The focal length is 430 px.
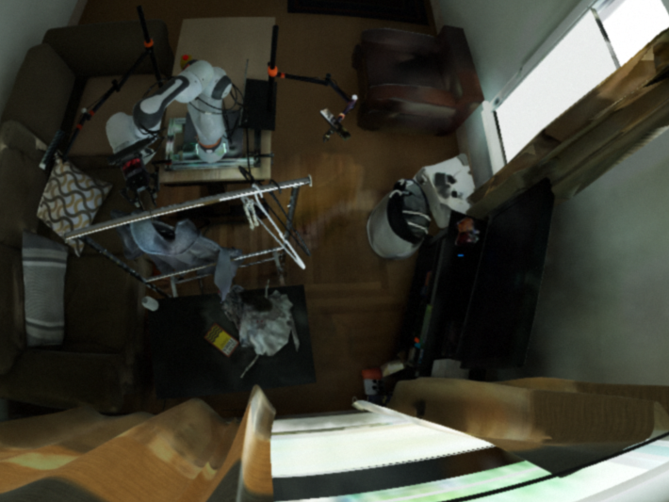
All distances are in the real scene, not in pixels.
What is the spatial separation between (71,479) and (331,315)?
236.0 cm

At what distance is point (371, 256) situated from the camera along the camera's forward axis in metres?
2.99

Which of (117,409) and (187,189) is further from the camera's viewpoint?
(187,189)

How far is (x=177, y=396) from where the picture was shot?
213.9cm

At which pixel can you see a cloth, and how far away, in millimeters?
[260,329], 2220 millimeters

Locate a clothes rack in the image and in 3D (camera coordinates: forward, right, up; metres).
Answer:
(176, 280), at (2.658, -1.032, -0.178)

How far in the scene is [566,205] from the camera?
6.756ft

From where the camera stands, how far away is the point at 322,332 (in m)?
2.80

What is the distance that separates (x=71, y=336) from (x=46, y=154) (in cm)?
111.9

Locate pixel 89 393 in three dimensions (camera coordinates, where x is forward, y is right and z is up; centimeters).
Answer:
(182.8, -125.2, -68.3)

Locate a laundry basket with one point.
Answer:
(404, 229)

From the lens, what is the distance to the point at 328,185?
3080mm

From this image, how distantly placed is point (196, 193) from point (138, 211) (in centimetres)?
167.2

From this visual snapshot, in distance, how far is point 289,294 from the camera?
7.811ft

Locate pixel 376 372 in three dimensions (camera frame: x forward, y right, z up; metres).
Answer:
(2.762, 0.274, -0.812)

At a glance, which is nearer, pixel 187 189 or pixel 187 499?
pixel 187 499

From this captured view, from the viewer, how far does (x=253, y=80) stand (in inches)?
92.72

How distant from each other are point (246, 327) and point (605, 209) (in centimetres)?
194.5

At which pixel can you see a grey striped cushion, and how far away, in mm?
[49, 330], 1991 mm

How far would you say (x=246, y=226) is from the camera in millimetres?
2907

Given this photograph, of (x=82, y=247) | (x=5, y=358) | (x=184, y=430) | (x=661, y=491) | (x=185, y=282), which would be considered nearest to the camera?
(x=661, y=491)
